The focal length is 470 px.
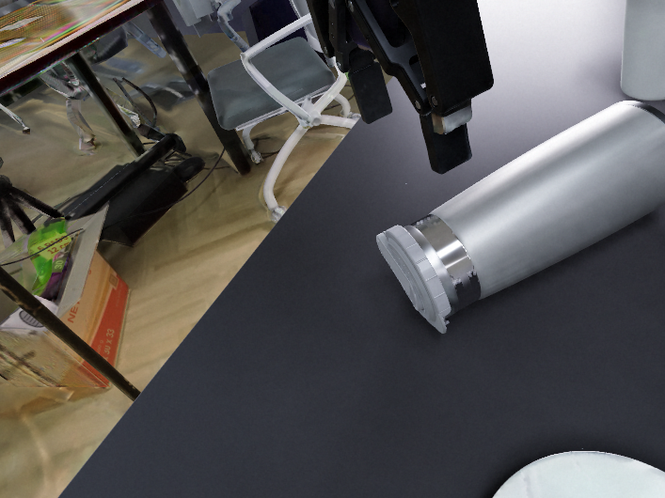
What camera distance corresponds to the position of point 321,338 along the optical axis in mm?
411

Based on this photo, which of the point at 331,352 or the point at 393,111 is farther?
the point at 393,111

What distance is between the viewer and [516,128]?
1.774 feet

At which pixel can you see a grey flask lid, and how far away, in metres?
(403,262), 0.343 metres

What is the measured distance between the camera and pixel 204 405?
1.309 ft

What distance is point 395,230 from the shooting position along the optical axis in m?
0.355

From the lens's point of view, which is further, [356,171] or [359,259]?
[356,171]

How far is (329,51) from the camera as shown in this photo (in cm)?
30.3

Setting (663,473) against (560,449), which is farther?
(560,449)

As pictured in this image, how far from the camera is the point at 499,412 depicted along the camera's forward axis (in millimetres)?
323

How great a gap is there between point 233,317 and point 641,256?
0.365 meters

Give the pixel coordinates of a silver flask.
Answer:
(590, 190)

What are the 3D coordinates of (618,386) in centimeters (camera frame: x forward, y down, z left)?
(31.0, 9.3, -19.4)

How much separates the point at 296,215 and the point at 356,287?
14.1 centimetres

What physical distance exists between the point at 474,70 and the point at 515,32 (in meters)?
0.635

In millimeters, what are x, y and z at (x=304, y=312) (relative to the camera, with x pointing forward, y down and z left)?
(437, 58, 25)

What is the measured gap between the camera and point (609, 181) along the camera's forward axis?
1.097 ft

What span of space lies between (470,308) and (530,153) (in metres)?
0.136

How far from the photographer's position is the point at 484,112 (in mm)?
583
